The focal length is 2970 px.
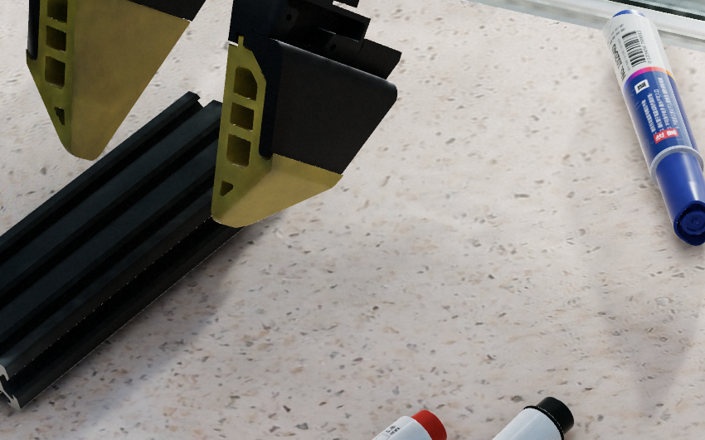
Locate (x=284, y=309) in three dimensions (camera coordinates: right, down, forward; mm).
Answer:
(-24, 31, 1021)

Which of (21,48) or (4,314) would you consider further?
(21,48)

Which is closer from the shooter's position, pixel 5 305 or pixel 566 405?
pixel 566 405

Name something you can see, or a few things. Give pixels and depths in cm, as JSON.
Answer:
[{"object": "blue marker pen", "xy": [637, 82], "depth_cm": 104.9}, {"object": "black aluminium profile bar", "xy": [44, 278], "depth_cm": 103.3}]

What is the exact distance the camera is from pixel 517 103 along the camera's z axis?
1090 millimetres

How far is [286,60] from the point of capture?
3.077 feet

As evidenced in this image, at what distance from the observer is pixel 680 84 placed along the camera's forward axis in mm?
1075

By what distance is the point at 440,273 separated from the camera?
3.336 ft

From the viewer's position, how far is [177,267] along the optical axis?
41.14 inches

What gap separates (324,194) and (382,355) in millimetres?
102

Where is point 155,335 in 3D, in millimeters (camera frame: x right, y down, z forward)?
(-68, 40, 1026)

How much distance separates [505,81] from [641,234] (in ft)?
0.39

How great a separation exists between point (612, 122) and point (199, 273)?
0.517ft

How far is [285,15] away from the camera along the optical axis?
93.8cm

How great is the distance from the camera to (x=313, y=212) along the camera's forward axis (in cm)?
106.4

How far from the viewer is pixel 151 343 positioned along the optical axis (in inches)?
40.28

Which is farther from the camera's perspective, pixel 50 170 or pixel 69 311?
pixel 50 170

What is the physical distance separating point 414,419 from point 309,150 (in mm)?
96
